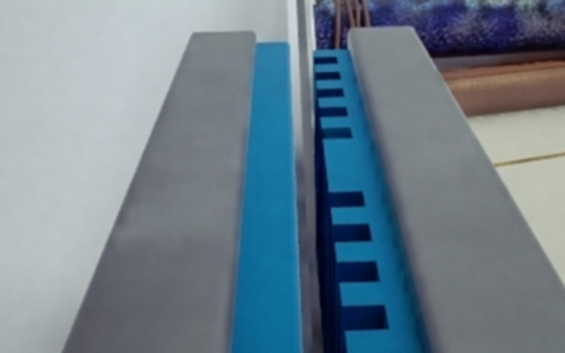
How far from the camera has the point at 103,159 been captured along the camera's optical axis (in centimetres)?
10.4

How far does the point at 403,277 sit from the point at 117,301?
0.01 meters

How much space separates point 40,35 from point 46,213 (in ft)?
0.12

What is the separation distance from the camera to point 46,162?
104 mm

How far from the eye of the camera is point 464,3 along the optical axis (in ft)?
1.41

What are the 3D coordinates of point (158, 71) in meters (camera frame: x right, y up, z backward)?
(-0.016, 0.014, -0.117)

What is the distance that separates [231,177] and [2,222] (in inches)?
2.06

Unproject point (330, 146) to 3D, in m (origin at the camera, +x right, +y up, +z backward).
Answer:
(0.003, 0.002, -0.060)

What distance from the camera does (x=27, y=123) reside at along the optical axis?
110mm

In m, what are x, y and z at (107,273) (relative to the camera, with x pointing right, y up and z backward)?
(-0.008, -0.005, -0.044)

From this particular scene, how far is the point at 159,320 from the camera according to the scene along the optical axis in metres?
0.04

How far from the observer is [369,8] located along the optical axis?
423 millimetres

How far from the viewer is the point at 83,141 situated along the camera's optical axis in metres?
0.11

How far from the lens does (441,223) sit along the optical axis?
1.85 inches

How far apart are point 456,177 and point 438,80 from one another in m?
0.02

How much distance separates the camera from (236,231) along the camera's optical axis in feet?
0.15
